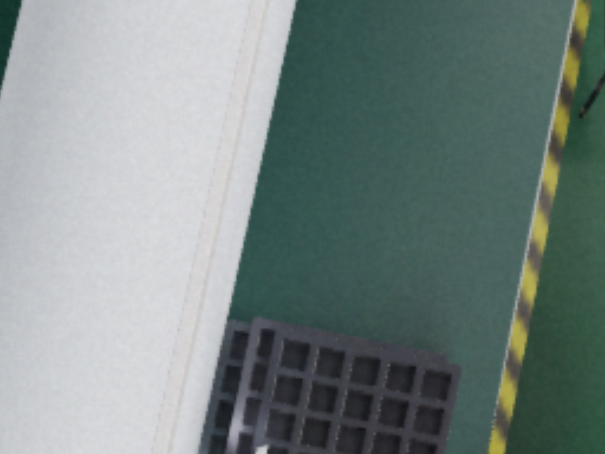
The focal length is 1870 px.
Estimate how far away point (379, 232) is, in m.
3.807
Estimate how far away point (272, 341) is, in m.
3.692
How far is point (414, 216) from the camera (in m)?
3.812
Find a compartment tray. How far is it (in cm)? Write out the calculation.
Location: (384, 443)
Opposite edges: (260, 404), (446, 443)
Apparent size = sqrt((446 - 260)^2 + (443 - 404)^2) = 190 px
Actual size: about 36.8 cm
Depth = focal length * actual size / apparent size = 1870 * 36.8 / 190 = 362.2 cm
